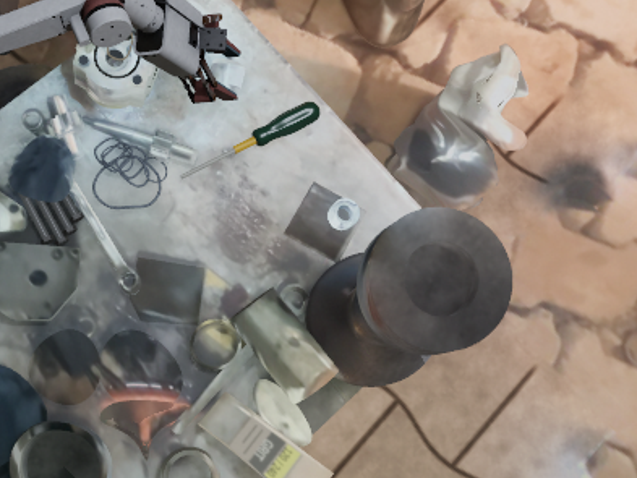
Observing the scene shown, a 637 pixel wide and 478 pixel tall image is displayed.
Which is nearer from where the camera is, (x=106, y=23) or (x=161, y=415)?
(x=106, y=23)

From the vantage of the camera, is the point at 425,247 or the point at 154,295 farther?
the point at 154,295

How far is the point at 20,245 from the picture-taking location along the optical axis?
1358mm

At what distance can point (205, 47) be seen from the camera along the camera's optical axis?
4.300 feet

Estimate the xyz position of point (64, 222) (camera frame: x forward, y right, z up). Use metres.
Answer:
(1.386, -0.326, 0.021)

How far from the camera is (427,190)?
1.732m

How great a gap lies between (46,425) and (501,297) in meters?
0.532

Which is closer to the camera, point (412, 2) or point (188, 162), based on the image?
point (188, 162)

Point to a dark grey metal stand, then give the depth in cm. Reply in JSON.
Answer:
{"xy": [380, 334], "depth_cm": 114.5}

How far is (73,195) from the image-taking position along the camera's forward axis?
1402 mm

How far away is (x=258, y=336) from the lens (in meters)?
1.350

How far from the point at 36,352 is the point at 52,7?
0.463m

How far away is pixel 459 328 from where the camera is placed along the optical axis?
1114 millimetres

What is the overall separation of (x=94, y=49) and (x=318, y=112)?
0.308 metres

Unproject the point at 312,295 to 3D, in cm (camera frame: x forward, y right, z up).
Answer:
(142.3, -0.9, -7.4)

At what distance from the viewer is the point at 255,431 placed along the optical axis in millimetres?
1356

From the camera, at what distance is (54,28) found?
1125 mm

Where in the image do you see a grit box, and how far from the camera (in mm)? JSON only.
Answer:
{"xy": [261, 448], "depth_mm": 1349}

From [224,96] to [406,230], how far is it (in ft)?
1.322
